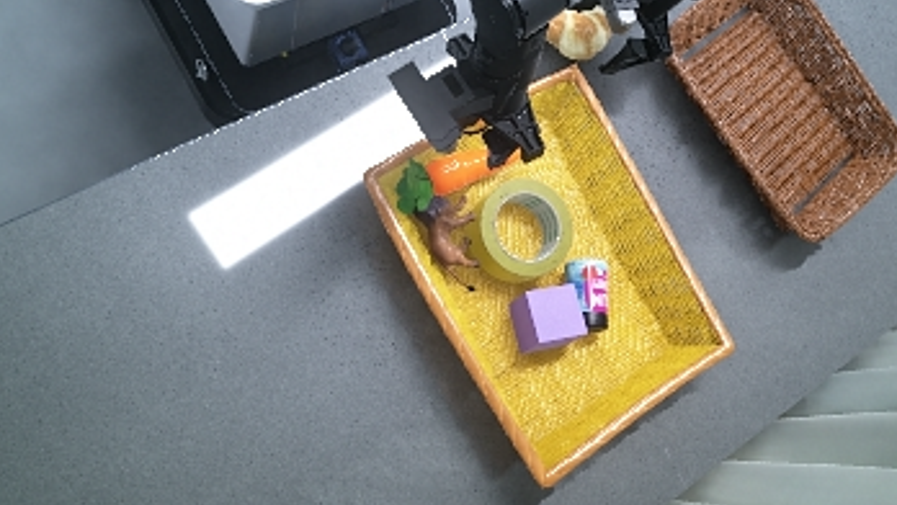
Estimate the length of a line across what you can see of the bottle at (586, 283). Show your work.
True span ≈ 5.7 cm
Edge pixels: (586, 258), (586, 311)
Span in pixels = 311 - 258 = 53 px
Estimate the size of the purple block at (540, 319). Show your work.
True span ≈ 7.7 cm
Edge pixels: (513, 326), (581, 309)
Span in pixels = √((581 - 513)² + (326 - 309)²) = 70 px
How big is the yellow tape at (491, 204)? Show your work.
True span ≈ 11.5 cm
Edge pixels: (478, 259), (564, 202)
Span in pixels = √((564 - 478)² + (259 - 202)²) = 103 px
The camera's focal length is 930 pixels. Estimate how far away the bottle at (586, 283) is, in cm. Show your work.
Distance = focal length × true span / span in pixels = 930 × 5.7 / 53 = 100.0 cm
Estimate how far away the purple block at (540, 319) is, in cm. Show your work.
Distance = focal length × true span / span in pixels = 930 × 7.7 / 70 = 102.3 cm
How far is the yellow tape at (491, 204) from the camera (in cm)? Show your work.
Distance = focal length × true span / span in pixels = 930 × 11.5 / 103 = 103.8 cm
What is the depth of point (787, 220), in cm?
110.1
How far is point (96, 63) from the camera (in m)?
1.800
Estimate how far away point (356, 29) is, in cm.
182.6
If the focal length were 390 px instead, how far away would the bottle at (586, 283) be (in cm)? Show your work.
Distance = focal length × true span / span in pixels = 390 × 5.7 / 53 = 41.9 cm
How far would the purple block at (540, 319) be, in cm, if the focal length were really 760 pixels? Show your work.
Distance = focal length × true span / span in pixels = 760 × 7.7 / 70 = 83.6 cm
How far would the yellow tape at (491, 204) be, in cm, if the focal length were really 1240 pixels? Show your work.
Distance = focal length × true span / span in pixels = 1240 × 11.5 / 103 = 138.4 cm
